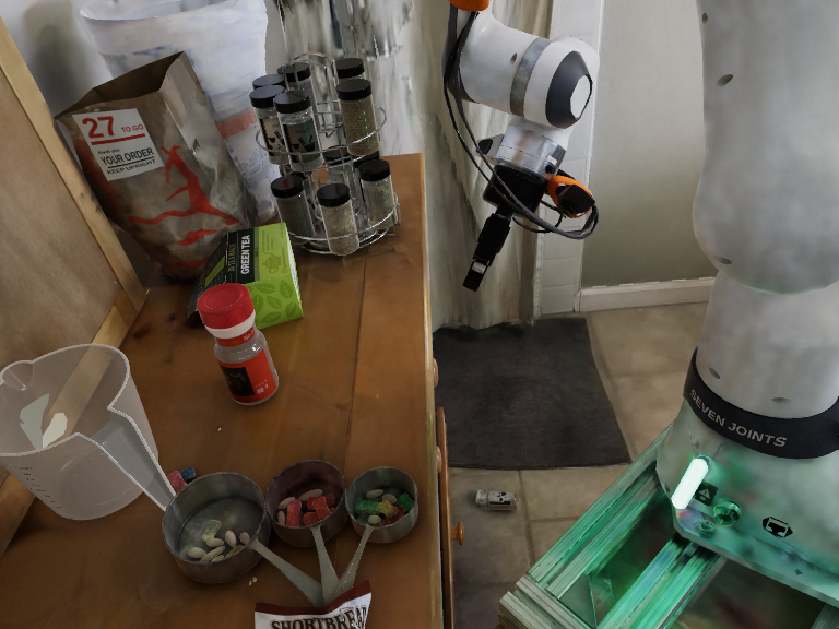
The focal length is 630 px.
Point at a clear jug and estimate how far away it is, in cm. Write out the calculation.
Position in the image: (93, 410)
Opposite edges: (43, 355), (101, 516)
Size in the image = sqrt((101 - 43)**2 + (516 - 355)**2) = 171 px
Actual size ~ 16.3 cm
Depth = focal length * actual size / size in the image = 630 * 16.3 / 171 = 60.1 cm
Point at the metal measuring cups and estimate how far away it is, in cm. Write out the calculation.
Position in the image: (226, 498)
Opposite edges: (163, 518), (394, 540)
Size in the image = sqrt((394 - 163)**2 + (540 - 518)**2) = 232 px
Actual size ~ 19.7 cm
Depth = focal length * actual size / size in the image = 630 * 19.7 / 232 = 53.5 cm
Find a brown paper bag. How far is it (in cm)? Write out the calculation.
Position in the image: (180, 208)
Opposite edges: (99, 203), (224, 144)
Size in the image = sqrt((224 - 99)**2 + (203 - 144)**2) = 138 px
Actual size ~ 17.4 cm
Depth = focal length * actual size / size in the image = 630 * 17.4 / 138 = 79.4 cm
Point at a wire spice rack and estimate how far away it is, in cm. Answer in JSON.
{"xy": [362, 226], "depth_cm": 92.9}
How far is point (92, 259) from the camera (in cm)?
76.5
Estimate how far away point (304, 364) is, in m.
0.737
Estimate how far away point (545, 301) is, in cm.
212.2
